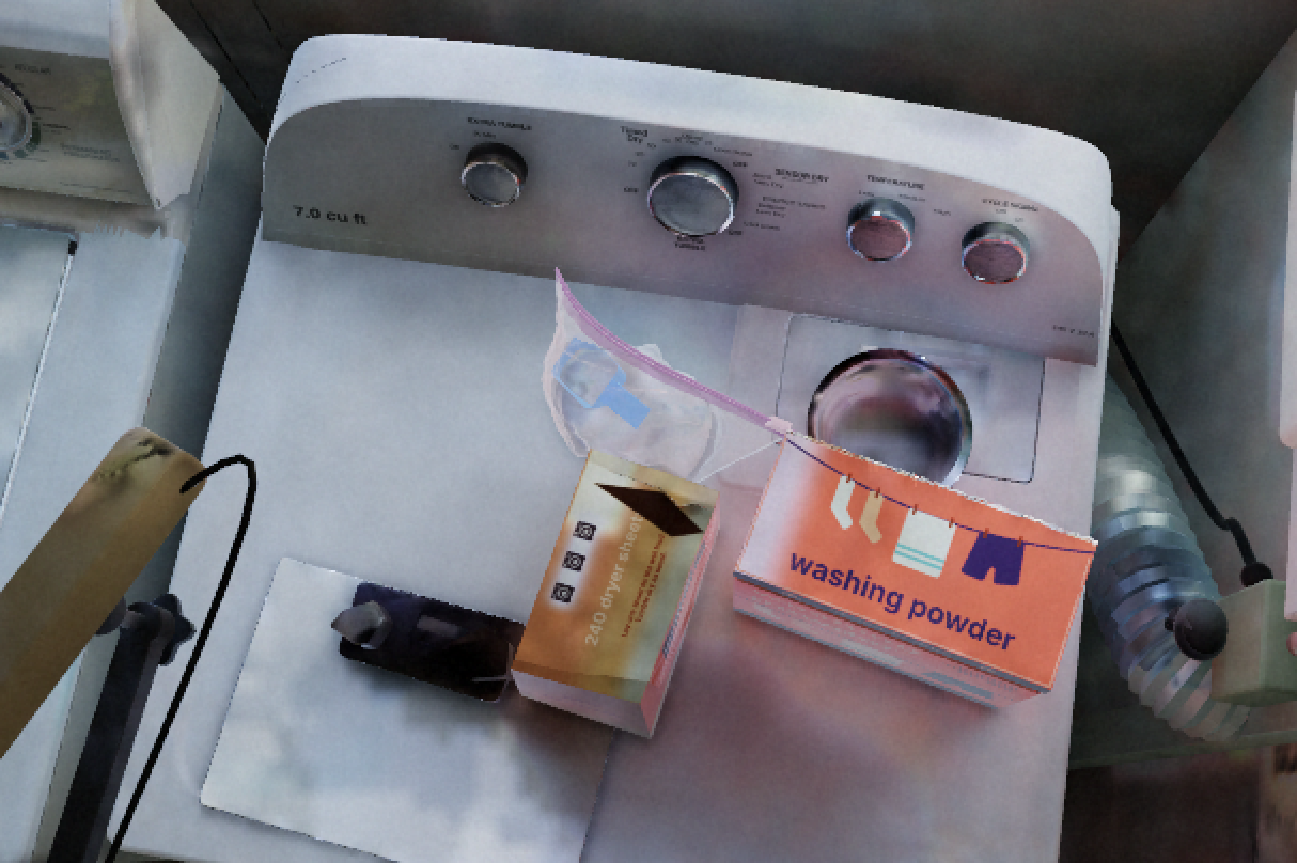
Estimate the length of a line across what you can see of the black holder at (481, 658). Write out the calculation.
Physical span ≈ 6.2 cm
Edges: (414, 678), (435, 600)
Span in pixels = sqrt((435 - 414)^2 + (678 - 600)^2) = 81 px
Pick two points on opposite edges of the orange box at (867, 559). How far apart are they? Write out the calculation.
Physical span ≈ 21.4 cm
Edges: (754, 518), (1067, 632)
Span in pixels = sqrt((1067 - 754)^2 + (632 - 518)^2) = 333 px
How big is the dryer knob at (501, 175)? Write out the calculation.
Physical span ≈ 4.9 cm
Edges: (463, 166), (525, 182)
Span in pixels = sqrt((525 - 463)^2 + (182 - 166)^2) = 64 px
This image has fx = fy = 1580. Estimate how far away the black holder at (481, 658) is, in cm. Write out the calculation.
Depth = focal length * physical span / span in pixels = 1580 * 6.2 / 81 = 120.9 cm
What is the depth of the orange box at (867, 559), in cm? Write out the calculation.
Depth = focal length * physical span / span in pixels = 1580 * 21.4 / 333 = 101.5 cm
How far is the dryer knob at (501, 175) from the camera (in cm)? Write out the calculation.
Depth = focal length * physical span / span in pixels = 1580 * 4.9 / 64 = 121.0 cm
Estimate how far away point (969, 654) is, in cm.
101.6
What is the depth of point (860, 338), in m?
1.30
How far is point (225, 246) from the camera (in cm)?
146.8
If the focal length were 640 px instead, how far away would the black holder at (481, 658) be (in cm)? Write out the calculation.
Depth = focal length * physical span / span in pixels = 640 * 6.2 / 81 = 49.0 cm
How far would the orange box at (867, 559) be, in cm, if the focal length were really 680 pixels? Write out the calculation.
Depth = focal length * physical span / span in pixels = 680 * 21.4 / 333 = 43.7 cm
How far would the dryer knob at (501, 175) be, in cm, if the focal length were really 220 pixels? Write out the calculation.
Depth = focal length * physical span / span in pixels = 220 * 4.9 / 64 = 16.8 cm
